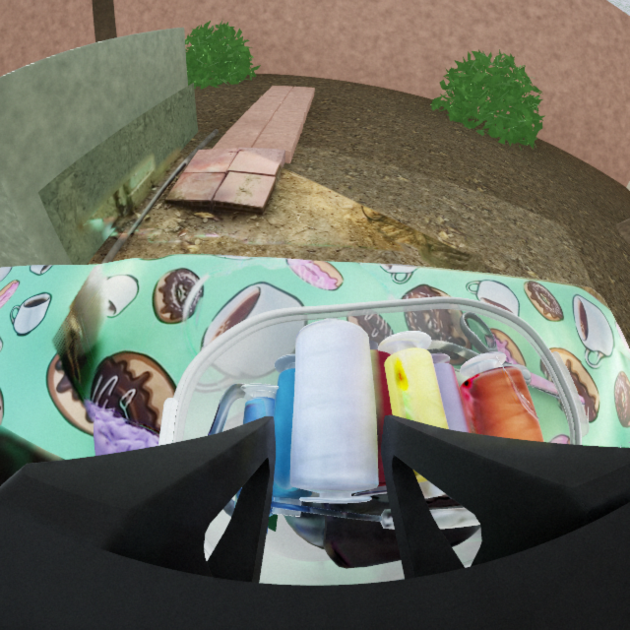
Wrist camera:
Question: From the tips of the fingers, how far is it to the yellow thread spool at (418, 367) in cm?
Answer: 4.3 cm

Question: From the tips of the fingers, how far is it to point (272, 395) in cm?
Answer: 4.2 cm

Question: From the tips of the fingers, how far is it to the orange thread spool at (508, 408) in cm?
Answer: 7.1 cm

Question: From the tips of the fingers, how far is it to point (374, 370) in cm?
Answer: 3.9 cm

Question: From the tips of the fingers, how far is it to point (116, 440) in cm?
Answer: 12.3 cm

